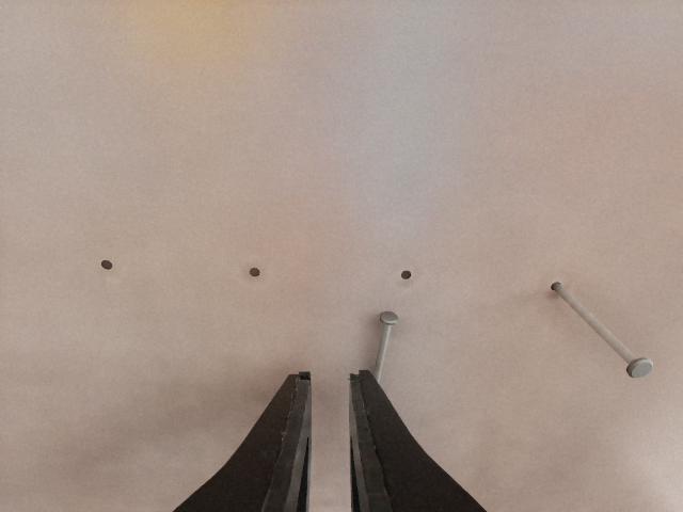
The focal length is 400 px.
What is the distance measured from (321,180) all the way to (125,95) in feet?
0.133

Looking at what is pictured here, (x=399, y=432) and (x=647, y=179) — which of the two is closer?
(x=399, y=432)

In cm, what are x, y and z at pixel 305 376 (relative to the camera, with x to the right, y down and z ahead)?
(-0.8, 2.8, 9.3)

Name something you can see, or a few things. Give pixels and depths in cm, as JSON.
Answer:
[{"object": "metal nail", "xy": [644, 366], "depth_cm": 7.4}]

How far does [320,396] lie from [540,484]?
0.086 metres

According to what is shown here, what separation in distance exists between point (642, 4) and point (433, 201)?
0.050 m

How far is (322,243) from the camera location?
0.296ft

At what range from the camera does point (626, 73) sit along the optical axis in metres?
0.076

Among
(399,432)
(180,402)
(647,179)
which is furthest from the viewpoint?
(180,402)

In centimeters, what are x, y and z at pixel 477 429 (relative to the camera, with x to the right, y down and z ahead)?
(4.2, 5.3, 12.1)

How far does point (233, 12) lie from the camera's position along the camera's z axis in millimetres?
69

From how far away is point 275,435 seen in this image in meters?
0.066

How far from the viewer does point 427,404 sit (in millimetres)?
115

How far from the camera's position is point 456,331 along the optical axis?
103mm

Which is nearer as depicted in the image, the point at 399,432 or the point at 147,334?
the point at 399,432

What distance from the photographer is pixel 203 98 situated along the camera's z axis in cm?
7.6

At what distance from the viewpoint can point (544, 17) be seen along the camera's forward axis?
0.072 meters

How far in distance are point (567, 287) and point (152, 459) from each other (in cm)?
12.9
